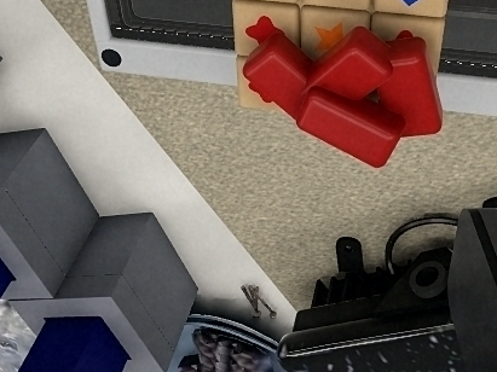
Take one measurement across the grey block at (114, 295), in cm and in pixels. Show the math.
Real size ≈ 10.6 cm
Edge pixels: (77, 255), (172, 358)
Size in pixels = √((172 − 77)² + (358 − 255)²) = 140 px
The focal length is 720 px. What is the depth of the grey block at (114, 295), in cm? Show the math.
Distance = focal length × real size ÷ size in pixels = 720 × 10.6 ÷ 140 = 54.5 cm
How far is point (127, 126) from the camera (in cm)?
50.4
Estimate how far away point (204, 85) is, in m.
0.402
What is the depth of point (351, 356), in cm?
41.8
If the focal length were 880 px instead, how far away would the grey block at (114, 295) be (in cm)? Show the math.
Distance = focal length × real size ÷ size in pixels = 880 × 10.6 ÷ 140 = 66.6 cm
